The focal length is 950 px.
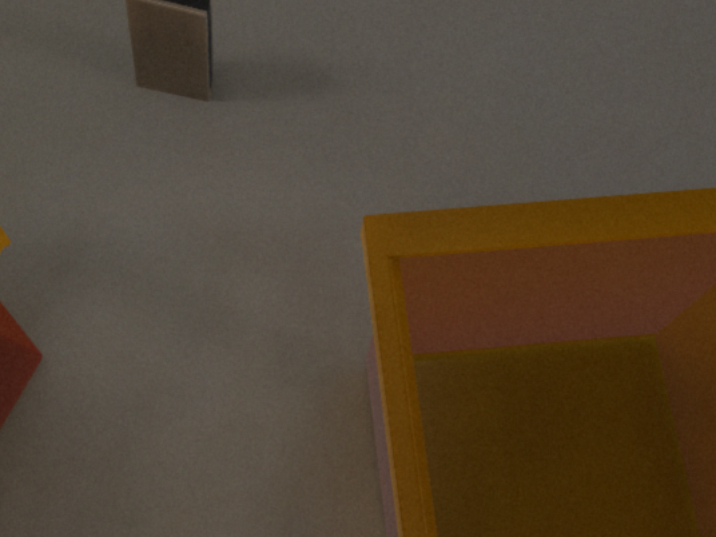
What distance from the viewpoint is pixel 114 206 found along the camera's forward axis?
0.433 metres

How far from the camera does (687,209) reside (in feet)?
1.020

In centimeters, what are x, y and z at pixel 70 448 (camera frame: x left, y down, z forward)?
(12.2, 7.6, 39.3)

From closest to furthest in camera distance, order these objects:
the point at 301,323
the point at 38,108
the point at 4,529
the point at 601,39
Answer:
the point at 4,529, the point at 301,323, the point at 38,108, the point at 601,39

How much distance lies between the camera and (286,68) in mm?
465

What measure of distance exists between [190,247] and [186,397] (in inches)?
2.74

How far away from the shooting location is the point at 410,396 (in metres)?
0.287

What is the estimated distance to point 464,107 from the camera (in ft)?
1.525

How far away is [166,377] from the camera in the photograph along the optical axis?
40.7 centimetres

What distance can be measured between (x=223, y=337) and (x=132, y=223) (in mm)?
69

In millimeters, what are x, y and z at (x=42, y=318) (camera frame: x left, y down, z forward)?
(140, 22, 412)

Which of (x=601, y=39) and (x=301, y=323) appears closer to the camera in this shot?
(x=301, y=323)

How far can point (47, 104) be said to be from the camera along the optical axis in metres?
0.449

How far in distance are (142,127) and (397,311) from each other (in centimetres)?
20.8

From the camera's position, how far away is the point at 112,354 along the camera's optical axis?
409mm

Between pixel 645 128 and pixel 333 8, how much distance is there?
165 mm

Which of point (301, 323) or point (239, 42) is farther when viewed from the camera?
point (239, 42)
